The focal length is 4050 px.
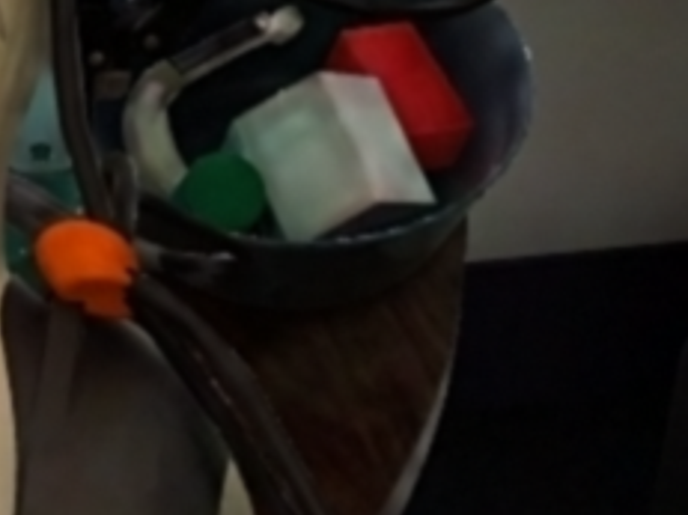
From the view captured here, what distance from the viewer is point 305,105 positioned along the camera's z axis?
1.44 m

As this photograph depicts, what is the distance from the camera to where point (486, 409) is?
2894 millimetres

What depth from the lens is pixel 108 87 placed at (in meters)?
1.30

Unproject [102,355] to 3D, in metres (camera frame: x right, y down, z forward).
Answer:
(-0.048, 0.020, 0.810)

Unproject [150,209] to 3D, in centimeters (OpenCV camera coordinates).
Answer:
(-4.4, -1.1, 92.6)

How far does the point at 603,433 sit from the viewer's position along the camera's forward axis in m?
2.88

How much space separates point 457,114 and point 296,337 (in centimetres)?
10.5

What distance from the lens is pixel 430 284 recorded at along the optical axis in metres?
1.49

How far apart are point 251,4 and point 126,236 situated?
726mm

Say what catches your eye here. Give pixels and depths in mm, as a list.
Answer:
- white brush [156,84]: 1483 mm

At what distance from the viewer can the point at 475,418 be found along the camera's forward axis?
2.89 meters

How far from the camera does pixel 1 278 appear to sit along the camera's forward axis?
82.3 cm

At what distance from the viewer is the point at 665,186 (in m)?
2.77
